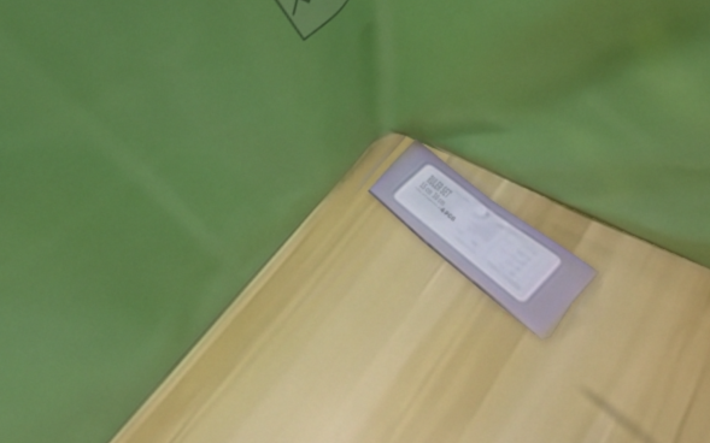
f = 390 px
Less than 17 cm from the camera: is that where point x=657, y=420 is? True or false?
false

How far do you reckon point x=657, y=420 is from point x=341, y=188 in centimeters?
roughly 35.3 cm

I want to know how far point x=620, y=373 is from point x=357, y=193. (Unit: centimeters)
roughly 29.8 cm

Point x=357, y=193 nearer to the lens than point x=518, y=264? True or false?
false

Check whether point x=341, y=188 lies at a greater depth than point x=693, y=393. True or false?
true

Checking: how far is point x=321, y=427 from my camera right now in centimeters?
roughly 34.4 cm

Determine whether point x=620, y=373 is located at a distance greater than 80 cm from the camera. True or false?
false

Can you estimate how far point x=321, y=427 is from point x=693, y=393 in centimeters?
roughly 29.8 cm

